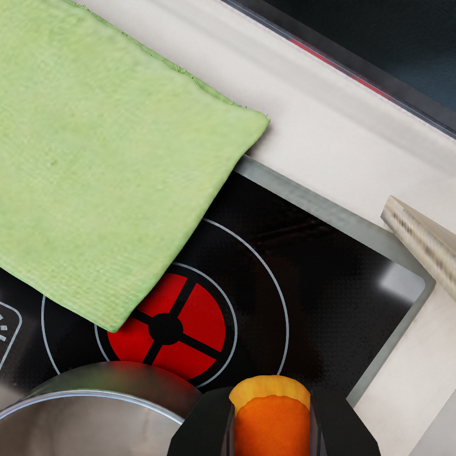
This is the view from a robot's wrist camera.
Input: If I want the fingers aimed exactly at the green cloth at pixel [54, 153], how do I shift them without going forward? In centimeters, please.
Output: 8.4 centimeters to the left; 8.7 centimeters up.
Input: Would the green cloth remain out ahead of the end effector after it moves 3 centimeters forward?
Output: Yes.
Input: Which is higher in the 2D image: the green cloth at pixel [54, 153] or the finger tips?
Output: The green cloth at pixel [54, 153].
